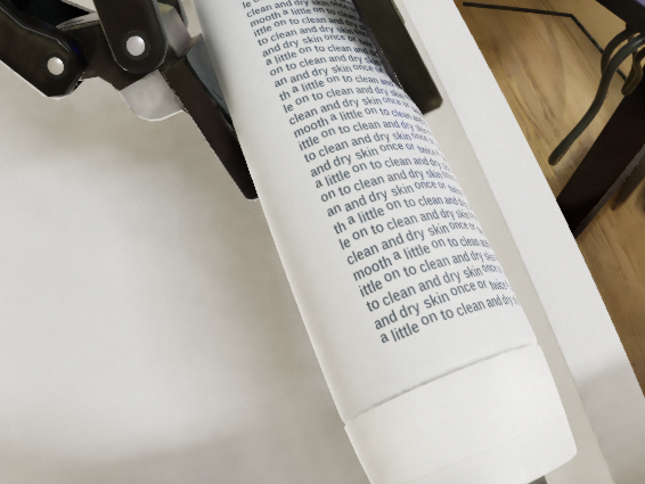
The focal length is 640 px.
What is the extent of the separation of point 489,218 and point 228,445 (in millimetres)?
102

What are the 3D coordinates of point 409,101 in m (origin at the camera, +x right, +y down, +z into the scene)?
(0.018, -0.029, 0.129)

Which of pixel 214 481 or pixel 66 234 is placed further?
pixel 66 234

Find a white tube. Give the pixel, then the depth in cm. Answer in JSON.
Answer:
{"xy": [366, 295], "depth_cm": 10.4}

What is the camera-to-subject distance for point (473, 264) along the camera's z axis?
10.6cm

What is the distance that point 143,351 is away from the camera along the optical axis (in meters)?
0.197

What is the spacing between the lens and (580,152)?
102.8 centimetres

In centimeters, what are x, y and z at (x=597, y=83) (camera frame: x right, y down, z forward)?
(51.2, -28.7, 108.1)

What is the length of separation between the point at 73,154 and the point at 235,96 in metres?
0.121

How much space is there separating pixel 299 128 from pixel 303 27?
0.025 metres

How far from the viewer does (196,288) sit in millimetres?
204

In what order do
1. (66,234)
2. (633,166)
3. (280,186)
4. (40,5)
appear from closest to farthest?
(280,186), (40,5), (66,234), (633,166)

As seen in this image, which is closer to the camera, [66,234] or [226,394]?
[226,394]

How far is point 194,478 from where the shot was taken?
0.182 m

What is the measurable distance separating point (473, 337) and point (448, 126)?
0.094 metres

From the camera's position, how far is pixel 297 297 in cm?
11.7

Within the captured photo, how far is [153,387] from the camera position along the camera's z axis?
0.631 ft

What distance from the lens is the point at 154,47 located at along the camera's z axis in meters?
0.122
